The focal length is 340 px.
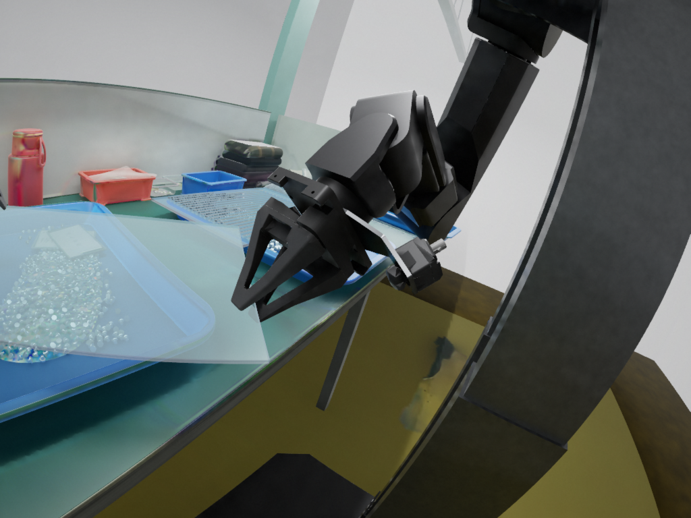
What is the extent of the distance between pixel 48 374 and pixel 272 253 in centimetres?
32.6

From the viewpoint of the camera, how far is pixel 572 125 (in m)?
0.189

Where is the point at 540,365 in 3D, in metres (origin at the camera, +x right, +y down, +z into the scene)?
(0.099, 0.054, 0.145)

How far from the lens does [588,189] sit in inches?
4.80

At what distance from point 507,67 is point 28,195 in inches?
28.70

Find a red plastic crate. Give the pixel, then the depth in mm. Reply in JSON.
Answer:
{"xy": [133, 190], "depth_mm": 567}

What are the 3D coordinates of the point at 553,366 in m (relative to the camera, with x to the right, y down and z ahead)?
(0.105, 0.054, 0.142)

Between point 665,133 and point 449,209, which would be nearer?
point 665,133

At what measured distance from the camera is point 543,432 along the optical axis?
14.7cm

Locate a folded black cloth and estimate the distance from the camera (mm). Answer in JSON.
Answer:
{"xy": [254, 168], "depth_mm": 878}

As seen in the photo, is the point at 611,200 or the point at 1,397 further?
the point at 1,397

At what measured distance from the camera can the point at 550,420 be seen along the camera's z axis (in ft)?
0.475

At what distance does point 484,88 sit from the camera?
1.193 ft

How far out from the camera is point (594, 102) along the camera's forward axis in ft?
0.367

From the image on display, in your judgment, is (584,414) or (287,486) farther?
(287,486)

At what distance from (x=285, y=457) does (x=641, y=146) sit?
912 millimetres

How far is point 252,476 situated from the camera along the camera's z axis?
676 mm

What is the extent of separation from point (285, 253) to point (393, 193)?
0.100 meters

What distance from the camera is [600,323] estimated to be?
0.417 feet
